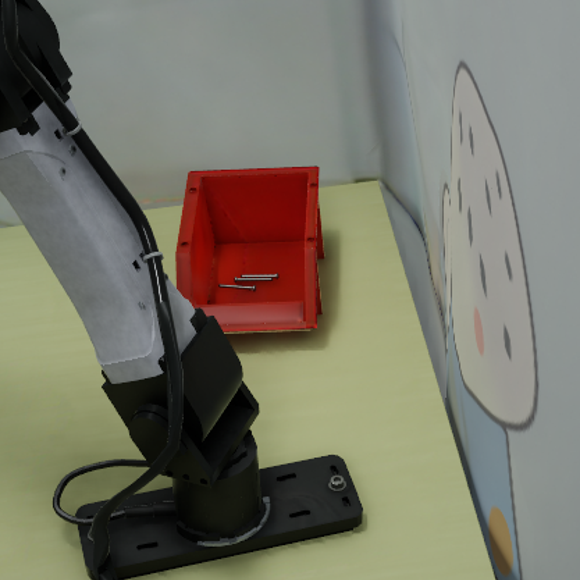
How far is point (x=11, y=348) from where the picture was taken (m)? No need to be exact. Tell me briefly. -> Point (x=11, y=348) sits 1.5 m from the camera.
From where this photo was taken, how far away is point (x=127, y=252) (m)? No need to be exact. Tell me briefly. -> The camera's distance to point (x=127, y=252) comes out to 1.2 m.
Compare the depth of point (x=125, y=331) and the red storage box located at (x=267, y=224). Which is farther? Answer in a sentence. -> When point (x=125, y=331) and the red storage box located at (x=267, y=224) are compared by camera distance, the farther is the red storage box located at (x=267, y=224).
Along the viewing direction, how far away is point (x=96, y=448) (m)? No need to be exact. Tell me briefly. -> The camera is separated from point (x=96, y=448) by 1.4 m.
Depth to point (x=130, y=264), please. Give it in m. No need to be exact. Tell me briefly. -> Point (x=130, y=264) is at a depth of 1.2 m.
How far off is point (x=29, y=515) from whoever took this picture (m)? No need to be exact. Answer in a sentence. -> Relative to the camera, point (x=29, y=515) sits at a depth of 1.3 m.
